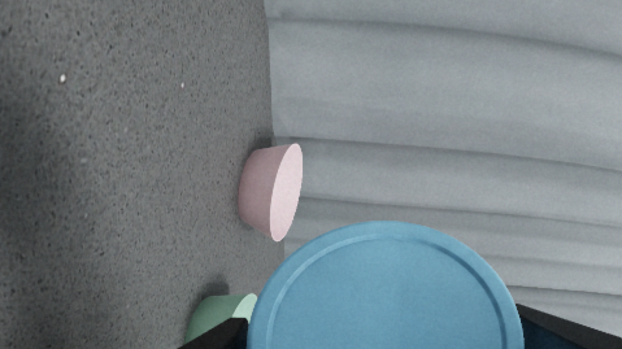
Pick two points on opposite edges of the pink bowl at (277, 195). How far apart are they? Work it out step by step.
True size ≈ 9.6 cm
Edges: (258, 230), (279, 146)
Size in pixels = sqrt((279 - 258)^2 + (230 - 146)^2) = 87 px
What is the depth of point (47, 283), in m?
0.226
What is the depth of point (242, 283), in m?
0.567
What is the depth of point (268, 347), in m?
0.084
